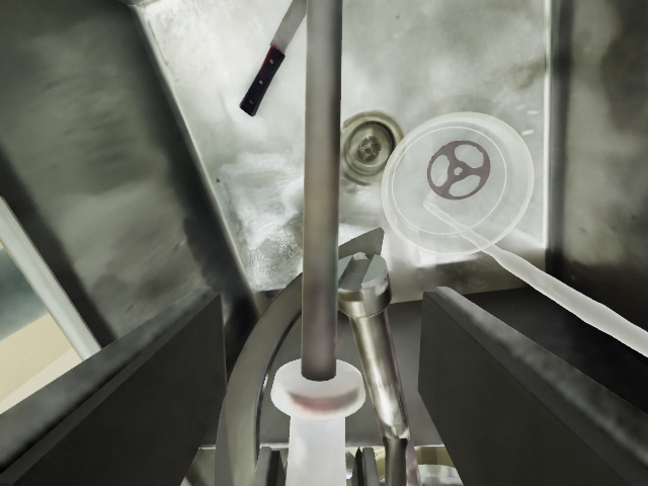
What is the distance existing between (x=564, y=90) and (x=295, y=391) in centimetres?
52.7

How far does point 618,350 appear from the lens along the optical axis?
1.268 feet

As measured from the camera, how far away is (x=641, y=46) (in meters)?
0.284

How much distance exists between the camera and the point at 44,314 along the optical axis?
62.0 cm

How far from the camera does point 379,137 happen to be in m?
0.534

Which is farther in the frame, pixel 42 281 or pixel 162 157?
pixel 162 157

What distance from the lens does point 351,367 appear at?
0.336 feet

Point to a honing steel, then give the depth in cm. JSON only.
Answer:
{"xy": [325, 408], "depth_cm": 8.2}

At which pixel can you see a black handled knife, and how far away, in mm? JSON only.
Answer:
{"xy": [257, 86], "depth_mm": 478}

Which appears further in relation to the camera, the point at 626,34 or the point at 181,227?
the point at 181,227

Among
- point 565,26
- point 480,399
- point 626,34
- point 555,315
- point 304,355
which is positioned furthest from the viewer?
point 555,315

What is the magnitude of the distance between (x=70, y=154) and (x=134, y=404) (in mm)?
419

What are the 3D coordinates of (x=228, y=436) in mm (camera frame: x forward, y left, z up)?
(270, 89, -181)

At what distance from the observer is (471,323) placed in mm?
55

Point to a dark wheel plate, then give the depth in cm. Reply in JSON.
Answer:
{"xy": [447, 149], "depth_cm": 47.7}

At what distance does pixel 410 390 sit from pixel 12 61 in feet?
1.982

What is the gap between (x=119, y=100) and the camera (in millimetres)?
413

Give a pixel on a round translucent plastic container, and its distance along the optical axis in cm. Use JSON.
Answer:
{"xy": [407, 167], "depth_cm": 51.2}

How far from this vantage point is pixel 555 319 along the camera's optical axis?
46.2cm

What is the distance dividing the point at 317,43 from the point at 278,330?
29.1 centimetres

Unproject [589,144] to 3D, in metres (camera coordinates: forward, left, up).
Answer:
(0.374, -0.343, 0.128)
